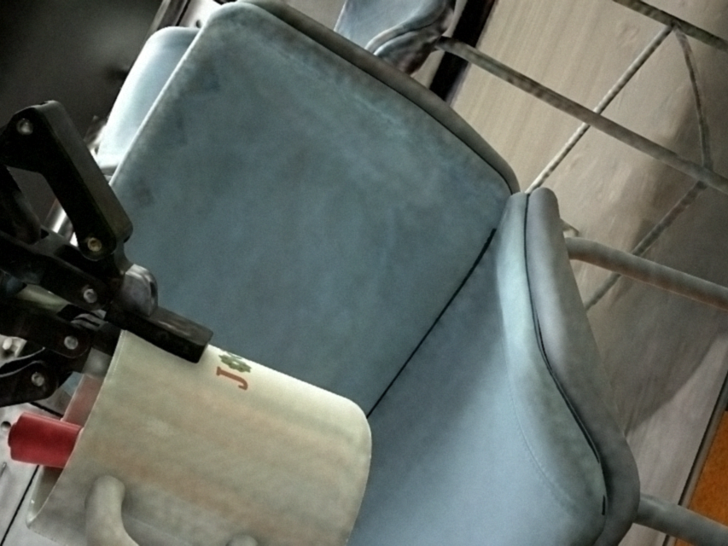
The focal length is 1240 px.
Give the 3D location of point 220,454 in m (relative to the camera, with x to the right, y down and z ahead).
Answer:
(-0.051, 0.064, 0.435)

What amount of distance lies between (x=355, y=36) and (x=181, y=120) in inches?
39.04

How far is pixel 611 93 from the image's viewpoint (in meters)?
2.197

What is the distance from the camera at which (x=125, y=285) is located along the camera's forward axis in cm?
44.8

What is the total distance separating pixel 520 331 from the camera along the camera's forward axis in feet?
2.645

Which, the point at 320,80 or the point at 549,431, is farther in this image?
the point at 320,80

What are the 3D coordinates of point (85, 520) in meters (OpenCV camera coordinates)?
(-0.097, 0.087, 0.432)

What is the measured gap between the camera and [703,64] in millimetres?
2254

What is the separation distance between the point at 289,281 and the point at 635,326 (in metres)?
1.038

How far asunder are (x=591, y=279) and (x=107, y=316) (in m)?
1.897

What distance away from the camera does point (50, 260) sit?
441 millimetres

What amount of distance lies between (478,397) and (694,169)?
0.934 meters

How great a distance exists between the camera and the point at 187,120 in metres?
1.124

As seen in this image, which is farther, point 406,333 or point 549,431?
point 406,333

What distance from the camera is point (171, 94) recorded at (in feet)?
3.678

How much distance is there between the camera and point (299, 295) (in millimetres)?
1161

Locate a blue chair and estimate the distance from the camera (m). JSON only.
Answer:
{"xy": [367, 24], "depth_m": 2.034}

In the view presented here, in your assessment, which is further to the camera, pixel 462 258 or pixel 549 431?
pixel 462 258
